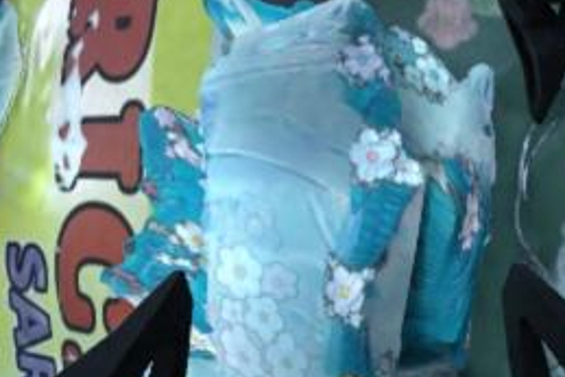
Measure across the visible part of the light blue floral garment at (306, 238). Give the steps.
Actual span ≈ 9.3 cm
Endpoints: (202, 243), (418, 234)
Span in pixels = √((418 − 202)² + (243 − 234)²) = 216 px
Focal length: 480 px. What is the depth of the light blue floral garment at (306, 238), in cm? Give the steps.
Distance = focal length × actual span ÷ span in pixels = 480 × 9.3 ÷ 216 = 20.7 cm
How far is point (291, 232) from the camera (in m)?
0.201
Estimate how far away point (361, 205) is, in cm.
19.3
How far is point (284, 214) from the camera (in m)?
0.201
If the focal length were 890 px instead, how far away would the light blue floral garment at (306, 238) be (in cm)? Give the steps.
Distance = focal length × actual span ÷ span in pixels = 890 × 9.3 ÷ 216 = 38.3 cm
